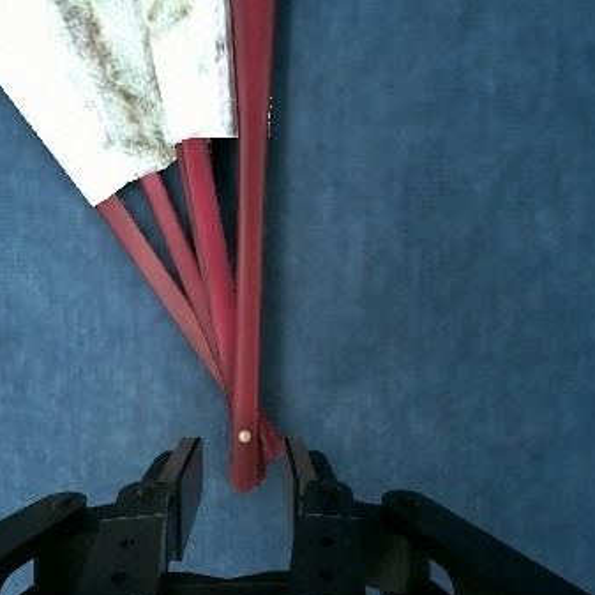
What about the paper fan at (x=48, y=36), within 0.097 metres of the jaw tips? Answer: No
How deep is the surface at (x=332, y=30) relative to the fingertips, in the gripper's pointing direction? Answer: Approximately 0.033 metres
Work out how the tool tip must move in its own frame to touch the surface at (x=375, y=260). Answer: 0.055 metres to the right, 0.074 metres up, 0.035 metres forward
How far above or below the gripper's pointing line is the surface at (x=332, y=30) in the wrist camera image? Answer: 0.166 metres up
Before grasping the surface at (x=332, y=30), does the gripper need to go left? Answer: No
